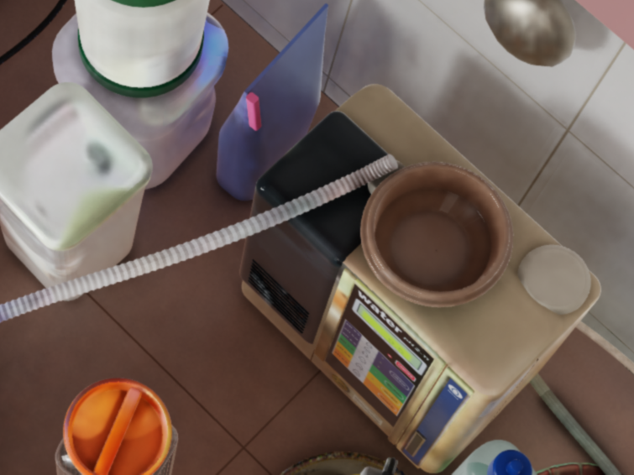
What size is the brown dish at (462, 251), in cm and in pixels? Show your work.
True size ≈ 10.5 cm
Edges: (360, 234), (513, 234)
Apparent size = 513 − 360 = 153 px
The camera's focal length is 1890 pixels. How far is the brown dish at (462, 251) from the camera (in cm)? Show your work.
Distance from the camera = focal length × true size / apparent size = 1890 × 10.5 / 153 = 129.7 cm
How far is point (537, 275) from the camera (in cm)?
134.4
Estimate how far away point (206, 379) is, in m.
1.612
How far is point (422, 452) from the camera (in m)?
1.510
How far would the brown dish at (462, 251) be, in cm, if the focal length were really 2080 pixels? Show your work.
Distance from the camera = focal length × true size / apparent size = 2080 × 10.5 / 153 = 142.7 cm
